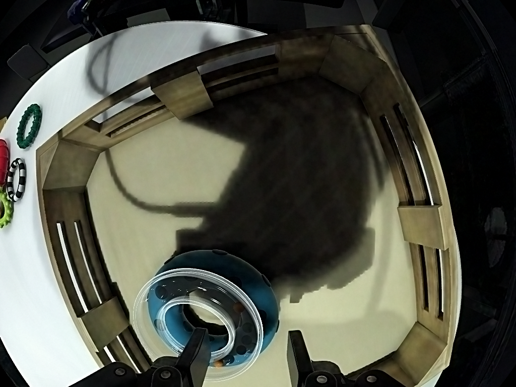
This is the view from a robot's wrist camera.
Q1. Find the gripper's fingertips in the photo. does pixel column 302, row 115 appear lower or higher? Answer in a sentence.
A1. In the photo, pixel column 302, row 115 appears higher than the gripper's fingertips.

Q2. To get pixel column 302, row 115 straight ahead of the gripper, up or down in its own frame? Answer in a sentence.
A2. In the gripper frame, the vertical direction toward pixel column 302, row 115 is up.

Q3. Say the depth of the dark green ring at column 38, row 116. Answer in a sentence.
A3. The dark green ring at column 38, row 116 sits about 0.155 meters away.

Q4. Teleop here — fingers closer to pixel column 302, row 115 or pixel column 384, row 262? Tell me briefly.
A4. pixel column 384, row 262

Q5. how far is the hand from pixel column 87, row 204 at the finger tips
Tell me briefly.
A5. 0.176 meters from the fingertips.

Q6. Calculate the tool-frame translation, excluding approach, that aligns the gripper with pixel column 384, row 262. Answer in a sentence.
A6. To line the gripper up with pixel column 384, row 262 in its own frame, it should move 0.110 meters right and 0.028 meters up.

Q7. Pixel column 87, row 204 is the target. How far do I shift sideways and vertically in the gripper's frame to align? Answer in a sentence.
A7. To center pixel column 87, row 204 on the tool axis, the gripper moves 0.151 meters left and 0.075 meters up.

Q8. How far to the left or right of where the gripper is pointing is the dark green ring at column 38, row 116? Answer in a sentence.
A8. That's 0.277 meters left.

